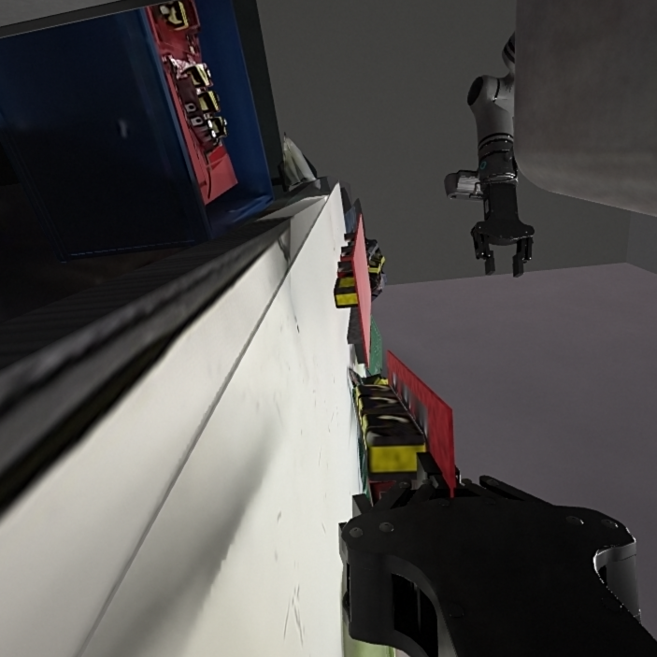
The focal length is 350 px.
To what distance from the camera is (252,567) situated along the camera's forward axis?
0.156m

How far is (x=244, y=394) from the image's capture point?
0.503 feet

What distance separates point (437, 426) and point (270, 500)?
8.4cm

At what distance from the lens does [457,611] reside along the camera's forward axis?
0.090m

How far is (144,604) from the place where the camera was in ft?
0.316

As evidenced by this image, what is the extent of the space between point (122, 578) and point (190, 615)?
0.116ft

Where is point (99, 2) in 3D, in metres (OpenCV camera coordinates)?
(-0.172, -0.249, 0.236)

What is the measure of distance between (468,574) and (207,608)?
79 millimetres

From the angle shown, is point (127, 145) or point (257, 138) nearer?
point (127, 145)

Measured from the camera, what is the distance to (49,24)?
0.261 metres

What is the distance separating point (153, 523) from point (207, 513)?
27 millimetres

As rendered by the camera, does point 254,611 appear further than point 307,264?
No

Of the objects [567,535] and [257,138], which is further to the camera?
[257,138]

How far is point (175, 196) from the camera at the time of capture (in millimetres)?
514

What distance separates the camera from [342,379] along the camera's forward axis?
0.406 meters

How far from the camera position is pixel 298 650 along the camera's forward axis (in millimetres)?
207

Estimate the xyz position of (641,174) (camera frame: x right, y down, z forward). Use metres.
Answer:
(0.124, -0.062, 0.123)

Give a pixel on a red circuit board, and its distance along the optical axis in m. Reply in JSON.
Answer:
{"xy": [353, 284], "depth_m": 0.383}
